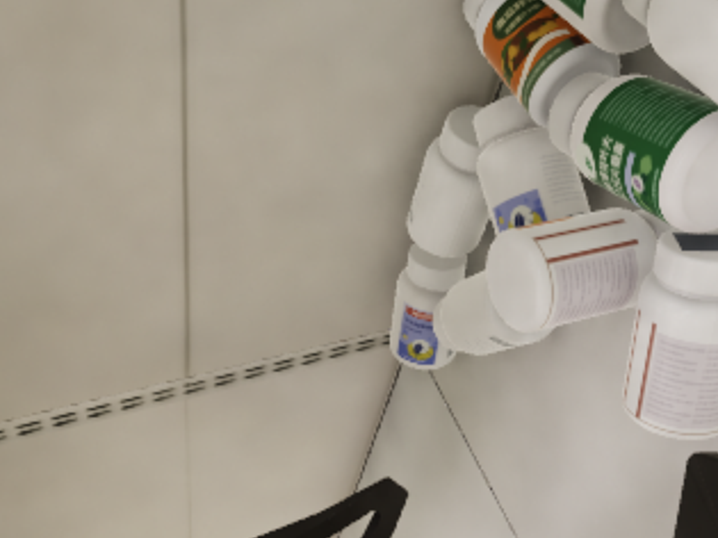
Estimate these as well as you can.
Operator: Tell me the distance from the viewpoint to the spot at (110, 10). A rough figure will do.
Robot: roughly 37 cm
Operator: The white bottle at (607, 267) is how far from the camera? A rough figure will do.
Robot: roughly 36 cm
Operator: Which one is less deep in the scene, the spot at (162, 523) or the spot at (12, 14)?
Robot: the spot at (12, 14)
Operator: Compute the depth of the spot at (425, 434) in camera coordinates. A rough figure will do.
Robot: roughly 70 cm
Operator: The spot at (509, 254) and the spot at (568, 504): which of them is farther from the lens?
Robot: the spot at (568, 504)
